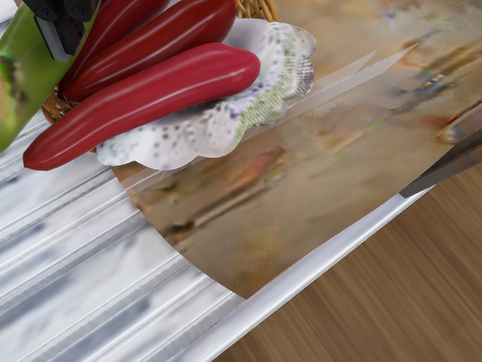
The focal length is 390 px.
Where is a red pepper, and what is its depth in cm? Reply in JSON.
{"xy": [89, 118], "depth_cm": 22.9}
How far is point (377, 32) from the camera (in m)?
0.342
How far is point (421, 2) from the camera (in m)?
0.360
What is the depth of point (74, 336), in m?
0.248
